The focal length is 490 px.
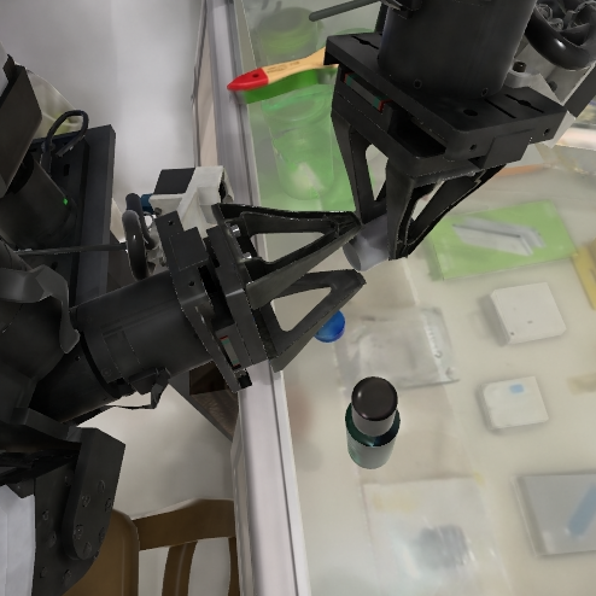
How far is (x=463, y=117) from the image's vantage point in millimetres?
191

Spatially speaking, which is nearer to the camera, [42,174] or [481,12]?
[481,12]

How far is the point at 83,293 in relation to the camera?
15.52 inches

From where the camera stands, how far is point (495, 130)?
19.1cm

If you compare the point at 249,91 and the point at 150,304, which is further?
the point at 249,91

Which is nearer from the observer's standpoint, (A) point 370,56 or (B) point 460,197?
(A) point 370,56

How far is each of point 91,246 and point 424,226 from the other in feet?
0.706

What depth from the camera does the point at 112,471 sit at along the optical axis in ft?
0.808

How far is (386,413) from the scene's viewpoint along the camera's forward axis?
21.7 cm

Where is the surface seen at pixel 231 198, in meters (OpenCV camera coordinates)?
(-0.048, -0.071, 0.347)

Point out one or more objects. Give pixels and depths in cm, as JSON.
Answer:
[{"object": "paint brush", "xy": [287, 77], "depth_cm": 47.4}, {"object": "dark green bottle", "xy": [377, 457], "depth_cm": 27.5}]

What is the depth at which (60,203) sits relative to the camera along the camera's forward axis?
0.405 m

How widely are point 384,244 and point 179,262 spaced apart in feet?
0.386

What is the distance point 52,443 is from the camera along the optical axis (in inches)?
9.19

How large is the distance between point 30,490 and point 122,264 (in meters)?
0.346

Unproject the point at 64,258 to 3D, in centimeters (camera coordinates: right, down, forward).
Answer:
(-19.2, -3.2, 40.1)

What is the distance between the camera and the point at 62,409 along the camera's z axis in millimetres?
249

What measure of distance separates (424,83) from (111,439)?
0.221 m
